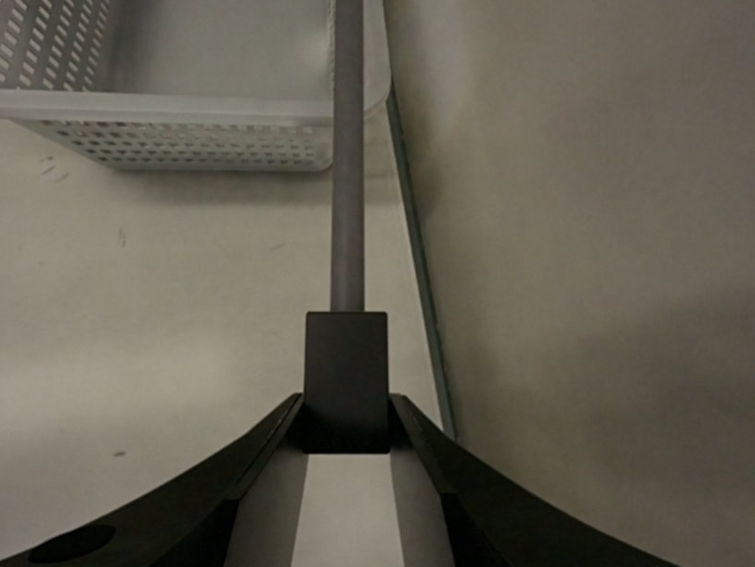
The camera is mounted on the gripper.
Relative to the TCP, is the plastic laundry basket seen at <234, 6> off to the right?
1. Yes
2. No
2

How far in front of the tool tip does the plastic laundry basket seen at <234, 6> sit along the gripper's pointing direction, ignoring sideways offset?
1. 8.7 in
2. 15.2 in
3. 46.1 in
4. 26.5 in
2

